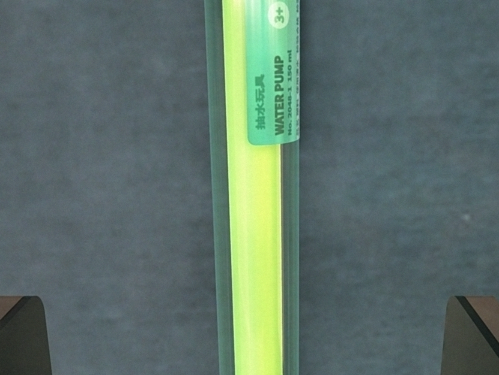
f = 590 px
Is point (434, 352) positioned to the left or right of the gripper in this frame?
right
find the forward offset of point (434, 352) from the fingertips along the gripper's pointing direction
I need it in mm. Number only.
106
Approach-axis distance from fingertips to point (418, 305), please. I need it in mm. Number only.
106
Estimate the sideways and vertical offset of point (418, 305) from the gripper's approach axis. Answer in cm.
right by 6, then down by 4
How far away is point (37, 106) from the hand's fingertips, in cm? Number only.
13
